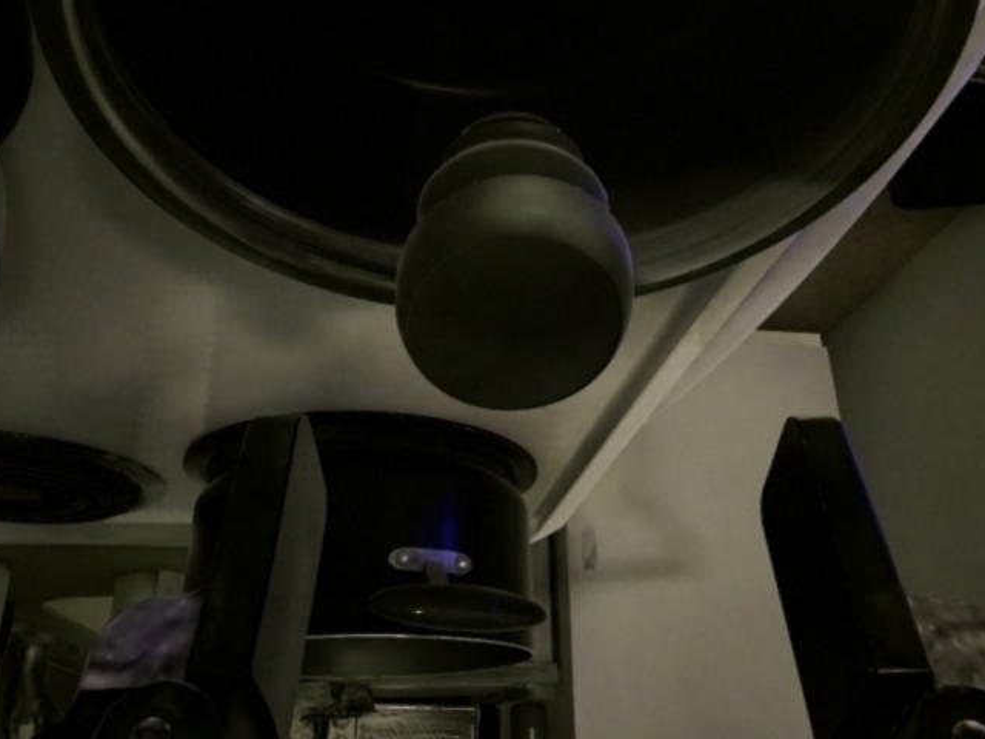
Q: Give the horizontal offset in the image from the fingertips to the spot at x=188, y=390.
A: Left 0.175 m.
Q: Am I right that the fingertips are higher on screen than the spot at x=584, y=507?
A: Yes.
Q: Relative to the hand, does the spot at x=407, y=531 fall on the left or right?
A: Left.
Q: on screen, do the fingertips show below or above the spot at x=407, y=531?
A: Above.
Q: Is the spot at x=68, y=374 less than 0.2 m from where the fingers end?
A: No.
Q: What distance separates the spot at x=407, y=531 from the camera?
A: 0.491 m.
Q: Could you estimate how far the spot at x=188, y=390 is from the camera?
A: 0.468 m.
